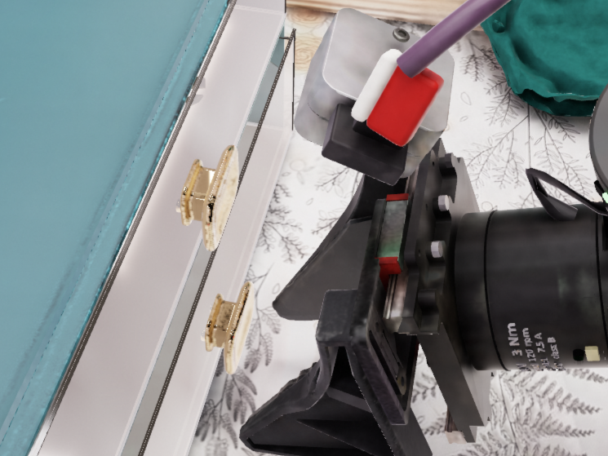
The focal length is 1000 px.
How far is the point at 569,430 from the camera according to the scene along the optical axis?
1.473 ft

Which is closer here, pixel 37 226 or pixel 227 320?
pixel 37 226

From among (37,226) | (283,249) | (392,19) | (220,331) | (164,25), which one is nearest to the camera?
(37,226)

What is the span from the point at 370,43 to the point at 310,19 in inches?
13.40

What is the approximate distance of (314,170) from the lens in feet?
1.812

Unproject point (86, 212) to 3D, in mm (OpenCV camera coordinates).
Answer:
(-68, -5, 313)

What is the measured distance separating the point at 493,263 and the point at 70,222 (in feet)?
0.454

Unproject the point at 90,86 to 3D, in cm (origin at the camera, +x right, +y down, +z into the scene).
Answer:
(-7.5, -5.0, 35.2)

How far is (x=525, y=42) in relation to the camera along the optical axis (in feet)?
1.885

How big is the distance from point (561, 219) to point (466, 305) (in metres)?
0.043

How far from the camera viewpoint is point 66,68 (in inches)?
14.10

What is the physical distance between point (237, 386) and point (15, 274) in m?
0.183

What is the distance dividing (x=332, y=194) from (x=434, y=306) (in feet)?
0.762

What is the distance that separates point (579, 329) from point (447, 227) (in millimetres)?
54

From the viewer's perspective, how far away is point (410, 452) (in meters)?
0.355

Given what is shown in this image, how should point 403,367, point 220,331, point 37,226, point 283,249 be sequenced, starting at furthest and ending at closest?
point 283,249, point 220,331, point 403,367, point 37,226

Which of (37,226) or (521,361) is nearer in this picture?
(37,226)

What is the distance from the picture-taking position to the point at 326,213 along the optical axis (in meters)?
0.531

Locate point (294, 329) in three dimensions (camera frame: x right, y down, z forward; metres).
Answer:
(-0.005, 0.049, 0.481)

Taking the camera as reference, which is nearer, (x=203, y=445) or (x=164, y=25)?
(x=164, y=25)

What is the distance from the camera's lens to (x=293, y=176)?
548 mm

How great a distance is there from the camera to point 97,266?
294 mm

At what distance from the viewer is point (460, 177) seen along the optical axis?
35.8 centimetres
